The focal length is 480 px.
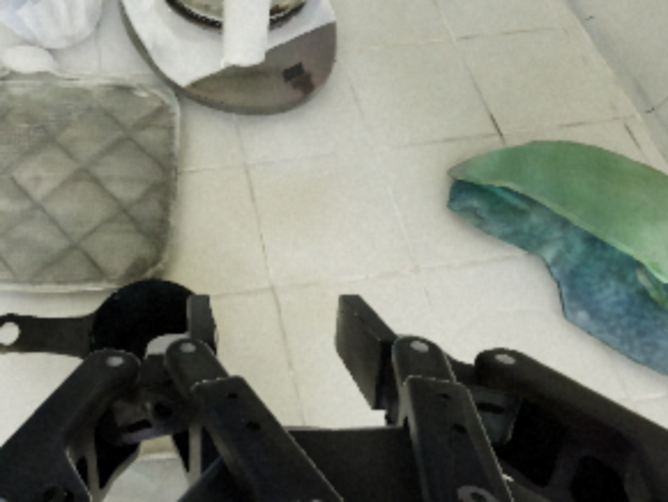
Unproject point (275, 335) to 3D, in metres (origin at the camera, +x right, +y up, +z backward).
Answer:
(-0.049, -0.060, -0.345)

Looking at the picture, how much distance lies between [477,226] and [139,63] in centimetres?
32.2

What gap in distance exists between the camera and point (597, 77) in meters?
0.533

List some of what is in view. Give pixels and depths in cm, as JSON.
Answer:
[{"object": "grey pot holder", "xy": [47, 196], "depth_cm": 32.6}]

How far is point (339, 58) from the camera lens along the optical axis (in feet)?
1.545

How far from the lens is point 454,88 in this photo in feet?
1.597

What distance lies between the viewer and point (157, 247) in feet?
1.101

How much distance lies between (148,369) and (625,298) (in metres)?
0.383

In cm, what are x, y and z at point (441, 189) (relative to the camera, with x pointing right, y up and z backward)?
(7.3, 5.0, -43.5)

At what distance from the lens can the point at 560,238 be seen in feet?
1.371

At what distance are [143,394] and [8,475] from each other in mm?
40

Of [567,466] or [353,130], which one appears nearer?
[567,466]

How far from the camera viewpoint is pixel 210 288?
34.4 centimetres

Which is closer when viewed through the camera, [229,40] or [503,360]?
[503,360]

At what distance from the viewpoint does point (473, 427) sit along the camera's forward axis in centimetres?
9.7

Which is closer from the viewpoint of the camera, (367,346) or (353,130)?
(367,346)

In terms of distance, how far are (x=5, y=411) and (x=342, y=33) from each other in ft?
1.442

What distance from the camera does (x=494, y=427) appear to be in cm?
13.5
